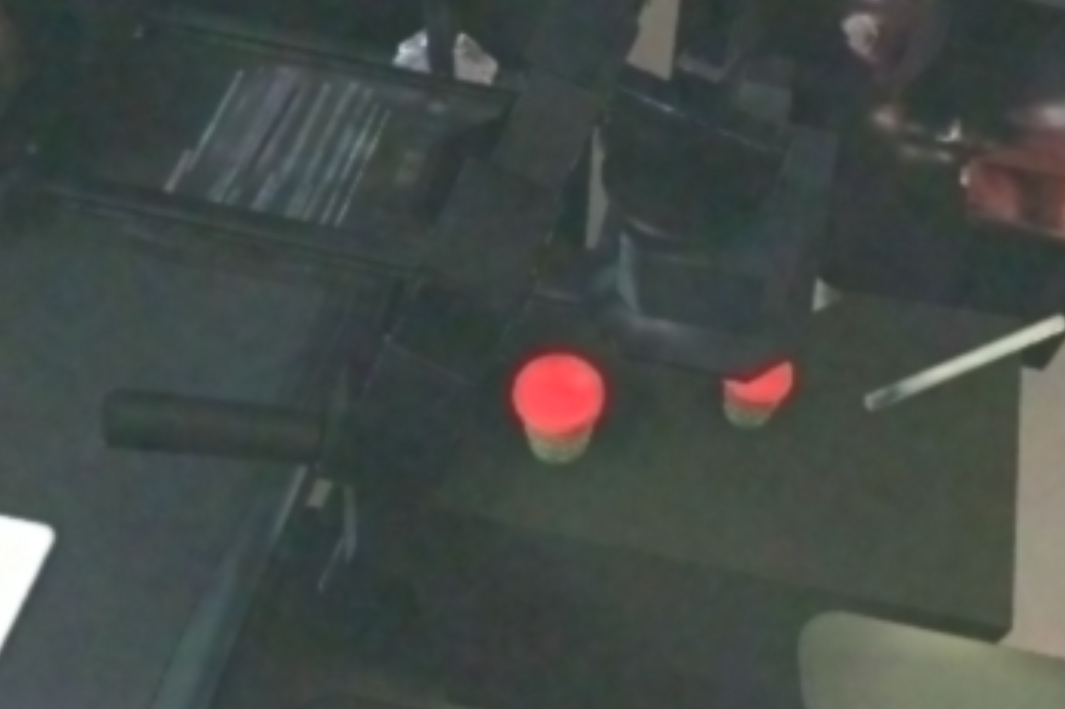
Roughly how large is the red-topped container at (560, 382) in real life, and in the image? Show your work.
True size ≈ 8.3 cm
Edge pixels: (544, 356), (581, 453)
Size in the image = √((581 − 544)² + (453 − 356)²) = 104 px
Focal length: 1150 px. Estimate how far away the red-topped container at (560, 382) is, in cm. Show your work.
Depth = focal length × true size / size in the image = 1150 × 8.3 / 104 = 91.8 cm
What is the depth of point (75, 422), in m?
0.700
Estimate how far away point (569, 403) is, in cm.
84.5
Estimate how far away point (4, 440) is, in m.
0.691
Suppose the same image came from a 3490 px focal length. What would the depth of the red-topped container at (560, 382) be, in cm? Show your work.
Depth = focal length × true size / size in the image = 3490 × 8.3 / 104 = 278.5 cm
